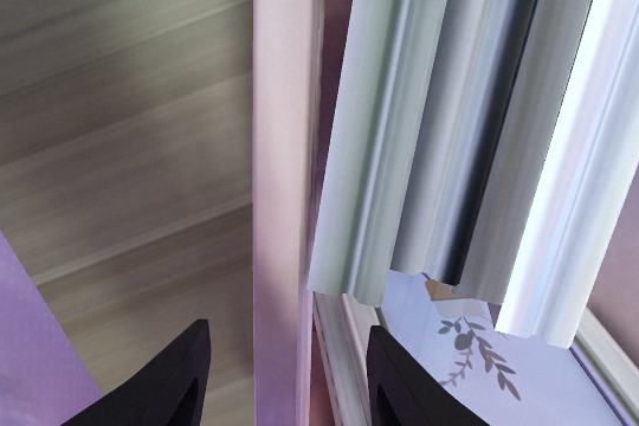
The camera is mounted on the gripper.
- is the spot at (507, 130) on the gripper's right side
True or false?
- True.
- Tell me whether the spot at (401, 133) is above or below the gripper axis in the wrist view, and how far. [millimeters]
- 55 millimeters up.
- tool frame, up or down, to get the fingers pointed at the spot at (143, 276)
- Down.
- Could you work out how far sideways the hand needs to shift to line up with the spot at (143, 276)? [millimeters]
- 112 millimeters to the left.
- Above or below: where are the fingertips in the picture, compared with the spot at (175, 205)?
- Below.
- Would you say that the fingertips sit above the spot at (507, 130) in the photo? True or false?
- False.
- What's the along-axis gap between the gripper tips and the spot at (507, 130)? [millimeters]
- 28 millimeters.
